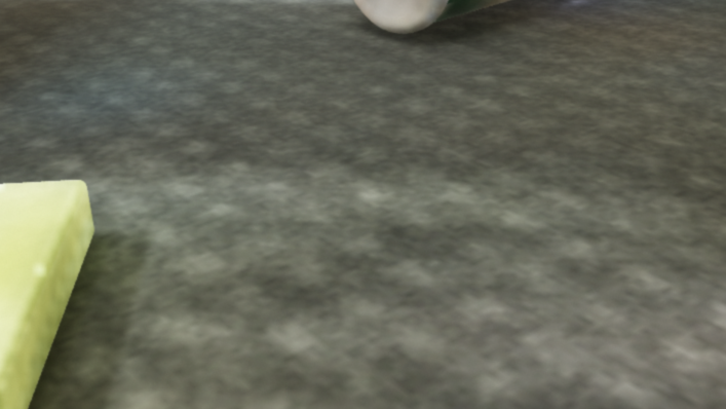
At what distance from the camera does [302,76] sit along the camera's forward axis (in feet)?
1.54

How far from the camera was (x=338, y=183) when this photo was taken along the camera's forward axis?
356 millimetres

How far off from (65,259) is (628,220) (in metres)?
0.19

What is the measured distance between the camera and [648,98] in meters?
0.43

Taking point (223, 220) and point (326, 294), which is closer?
point (326, 294)

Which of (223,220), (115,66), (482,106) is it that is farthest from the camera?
(115,66)

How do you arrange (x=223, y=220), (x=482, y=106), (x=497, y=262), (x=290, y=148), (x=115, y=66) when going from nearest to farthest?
(x=497, y=262) < (x=223, y=220) < (x=290, y=148) < (x=482, y=106) < (x=115, y=66)

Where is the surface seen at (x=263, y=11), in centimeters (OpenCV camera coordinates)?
(-6.5, -12.5, 58.0)

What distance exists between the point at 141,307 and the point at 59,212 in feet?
0.14

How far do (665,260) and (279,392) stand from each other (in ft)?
0.46

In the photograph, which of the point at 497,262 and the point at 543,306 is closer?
the point at 543,306

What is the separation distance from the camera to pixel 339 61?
48.9 cm

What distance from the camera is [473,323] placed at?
0.890 ft

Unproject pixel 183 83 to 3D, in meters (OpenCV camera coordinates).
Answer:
(-0.093, -0.062, 0.463)

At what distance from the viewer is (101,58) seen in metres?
0.50

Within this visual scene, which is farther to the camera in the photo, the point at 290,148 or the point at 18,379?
the point at 290,148

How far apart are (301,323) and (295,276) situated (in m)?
0.03

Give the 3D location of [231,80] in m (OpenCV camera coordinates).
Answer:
(-0.068, -0.064, 0.465)

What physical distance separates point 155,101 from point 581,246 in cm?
23.0

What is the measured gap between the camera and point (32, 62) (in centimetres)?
49.9

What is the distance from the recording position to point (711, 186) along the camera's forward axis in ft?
1.14

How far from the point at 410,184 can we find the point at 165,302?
0.374 ft

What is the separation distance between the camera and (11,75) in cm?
48.0
